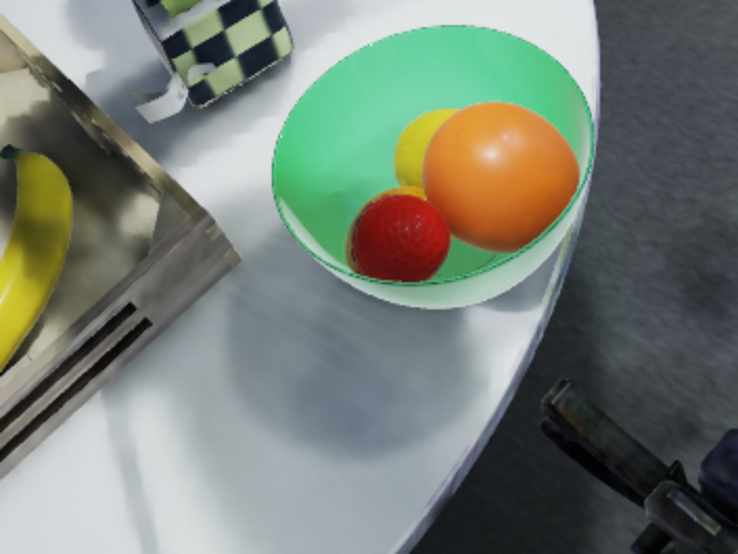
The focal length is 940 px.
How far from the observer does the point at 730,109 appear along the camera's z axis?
1.386 meters

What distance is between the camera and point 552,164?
0.426m

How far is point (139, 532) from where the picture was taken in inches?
19.32

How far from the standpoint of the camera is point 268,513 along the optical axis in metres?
0.481

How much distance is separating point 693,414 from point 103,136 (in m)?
0.861

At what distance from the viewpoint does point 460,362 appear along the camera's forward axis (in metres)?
0.496

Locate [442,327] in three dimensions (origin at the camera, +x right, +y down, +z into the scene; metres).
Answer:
(0.036, 0.025, 0.507)

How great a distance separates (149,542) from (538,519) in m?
0.783

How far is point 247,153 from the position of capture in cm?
59.1

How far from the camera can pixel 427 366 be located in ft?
1.635

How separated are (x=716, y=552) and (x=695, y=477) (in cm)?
87.0

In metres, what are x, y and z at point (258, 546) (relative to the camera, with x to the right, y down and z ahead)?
(-0.056, 0.132, 0.474)

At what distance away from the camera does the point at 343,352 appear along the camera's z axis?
512 millimetres
